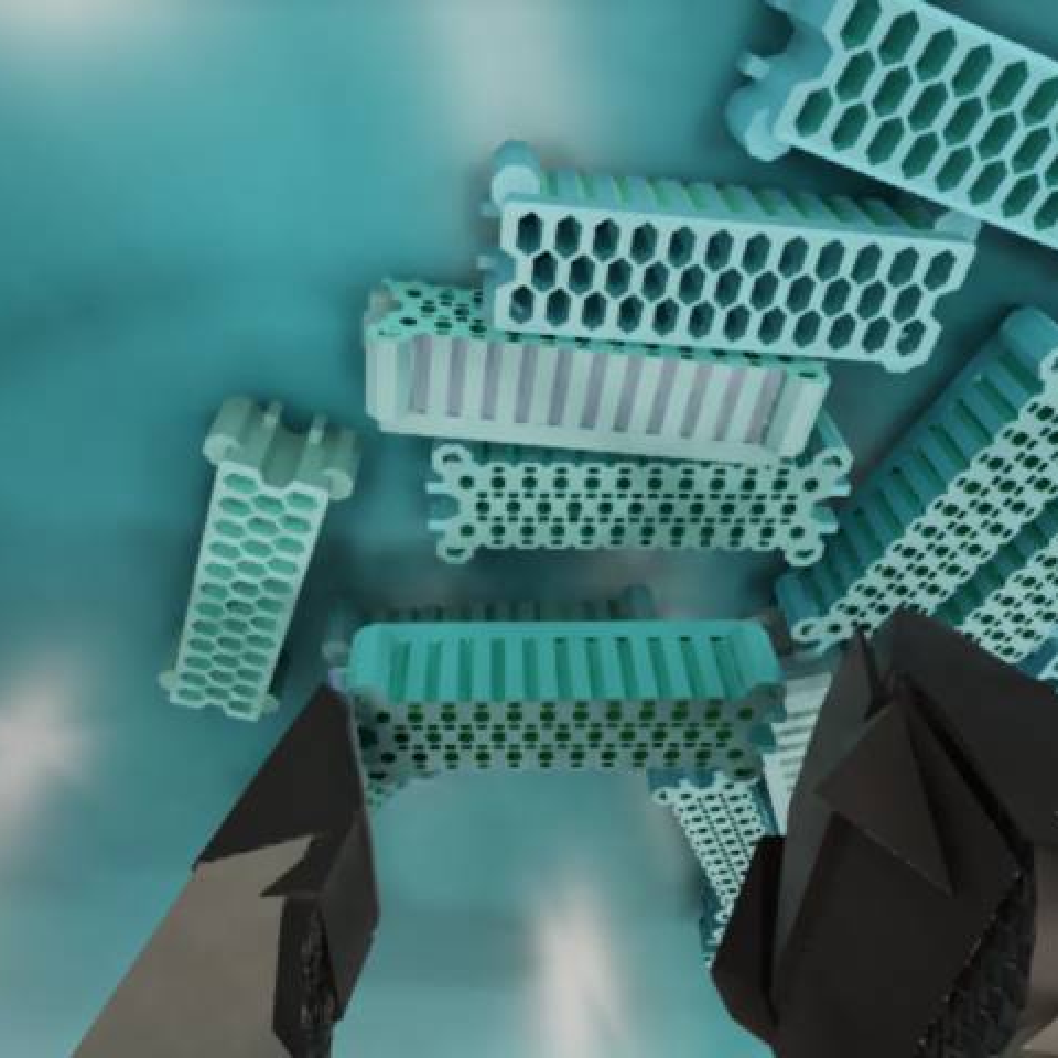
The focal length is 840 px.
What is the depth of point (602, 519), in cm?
10.7
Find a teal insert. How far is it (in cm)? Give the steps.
Pixel: (686, 721)
Opposite edges: (564, 621), (565, 769)
Size in pixels = √((565 − 564)² + (769 − 621)²) = 148 px
Real size ≈ 1.8 cm
Distance from the camera = focal length × real size / size in pixels = 840 × 1.8 / 148 = 10.2 cm
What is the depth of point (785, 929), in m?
0.09
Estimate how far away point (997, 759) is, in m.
0.06
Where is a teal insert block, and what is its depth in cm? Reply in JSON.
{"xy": [221, 640], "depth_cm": 12.2}
